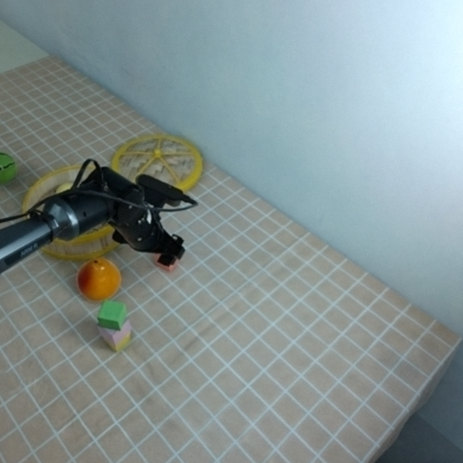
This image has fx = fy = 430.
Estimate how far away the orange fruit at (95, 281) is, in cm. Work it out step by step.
Actual span ≈ 7.9 cm
Edge pixels: (82, 295), (114, 263)
Span in pixels = √((114 − 82)² + (295 − 263)²) = 45 px
Distance from the camera = focal length × actual span / span in pixels = 430 × 7.9 / 45 = 75.5 cm
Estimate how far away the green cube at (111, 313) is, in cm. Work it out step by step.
Actual span ≈ 4.4 cm
Edge pixels: (109, 328), (114, 301)
Span in pixels = √((114 − 109)² + (328 − 301)²) = 27 px
Distance from the camera = focal length × actual span / span in pixels = 430 × 4.4 / 27 = 70.1 cm
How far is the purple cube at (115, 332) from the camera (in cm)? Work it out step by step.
Actual span ≈ 5.0 cm
Edge pixels: (101, 335), (131, 330)
Span in pixels = √((131 − 101)² + (335 − 330)²) = 30 px
Distance from the camera = focal length × actual span / span in pixels = 430 × 5.0 / 30 = 71.7 cm
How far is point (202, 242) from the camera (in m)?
0.91
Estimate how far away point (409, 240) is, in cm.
74.5
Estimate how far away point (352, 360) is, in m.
0.73
